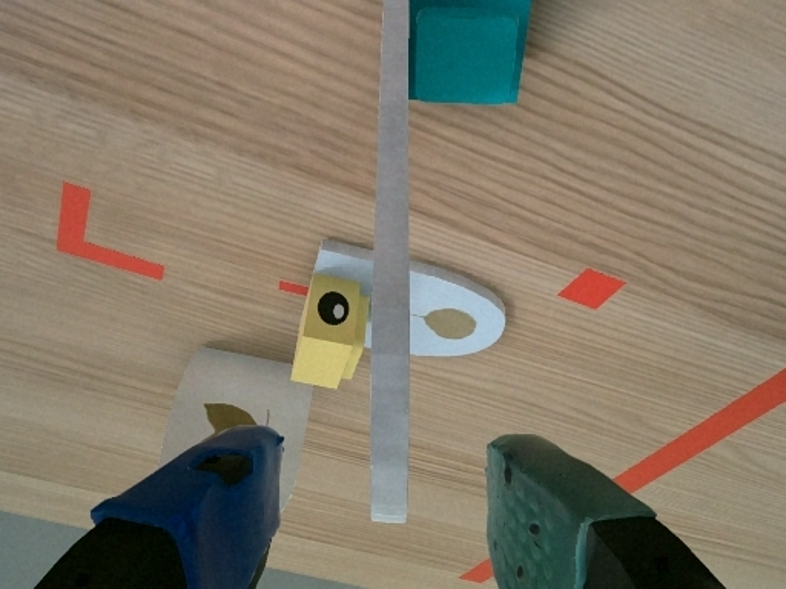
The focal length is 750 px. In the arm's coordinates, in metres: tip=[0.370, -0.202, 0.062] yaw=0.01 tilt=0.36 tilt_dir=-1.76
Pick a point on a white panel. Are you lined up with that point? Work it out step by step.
White panel: pixel (413, 62)
Going straight down, the gripper lands at: (406, 170)
Gap right in the picture: about -0.001 m
Gap up in the picture: about -0.009 m (measured in the arm's xy plane; from this camera angle, the point appears above the landing spot)
Picture right, in the arm's axes = (cos(yaw), sin(yaw)) = (cos(0.01), sin(0.01)) = (1.000, 0.010)
Picture up, in the arm's axes = (-sin(yaw), cos(yaw)) = (-0.010, 1.000)
Move = gap right * picture right + gap up * picture up = -0.001 * (1.000, 0.010) + (-0.009) * (-0.010, 1.000) = (-0.001, -0.009) m
New position = tip + move = (0.370, -0.202) + (-0.001, -0.009) = (0.369, -0.211) m
Distance to move = sqrt((-0.001)^2 + (-0.009)^2) = 0.009 m
Lined up (within 0.02 m)? 0.009 < 0.02, so yes
